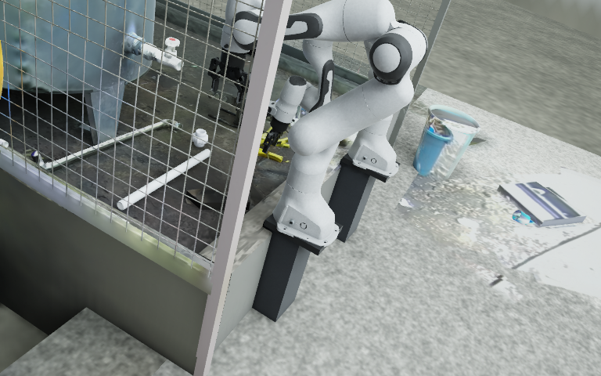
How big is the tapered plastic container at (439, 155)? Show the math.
Actual size ≈ 45.1 cm
Edges: (434, 179), (457, 109)
Size in pixels = sqrt((457 - 434)^2 + (179 - 109)^2) = 74 px
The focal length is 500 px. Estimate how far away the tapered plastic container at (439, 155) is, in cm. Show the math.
Distance from the camera = focal length * actual size / size in pixels = 500 * 45.1 / 74 = 304.7 cm
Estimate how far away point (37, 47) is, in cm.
160.5
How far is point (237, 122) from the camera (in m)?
2.277
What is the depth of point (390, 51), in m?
1.149
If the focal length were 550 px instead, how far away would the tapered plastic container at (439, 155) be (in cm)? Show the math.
Distance from the camera = focal length * actual size / size in pixels = 550 * 45.1 / 74 = 335.2 cm
